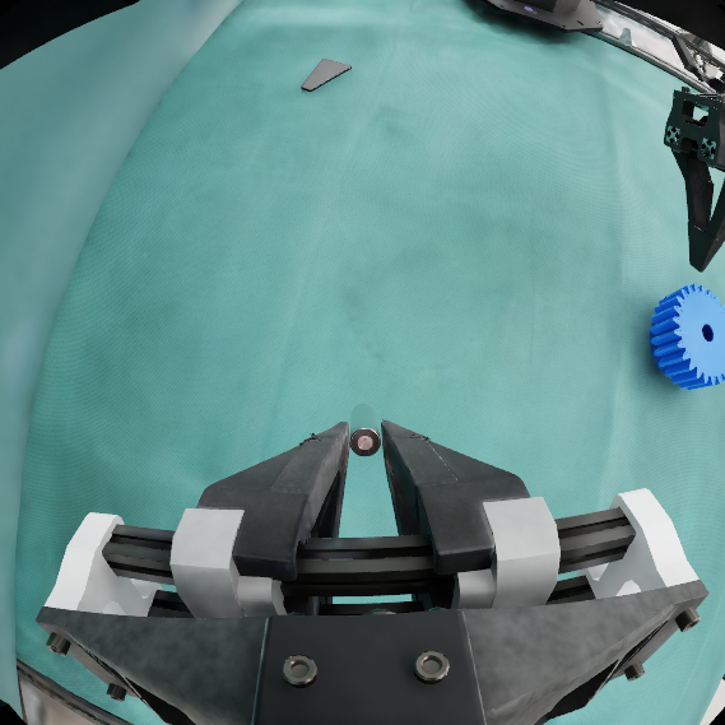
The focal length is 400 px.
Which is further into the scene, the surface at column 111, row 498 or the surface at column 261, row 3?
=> the surface at column 261, row 3
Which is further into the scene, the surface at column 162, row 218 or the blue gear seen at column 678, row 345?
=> the surface at column 162, row 218
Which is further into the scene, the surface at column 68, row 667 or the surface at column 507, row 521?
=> the surface at column 68, row 667
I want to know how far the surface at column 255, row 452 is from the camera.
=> 10.2 inches
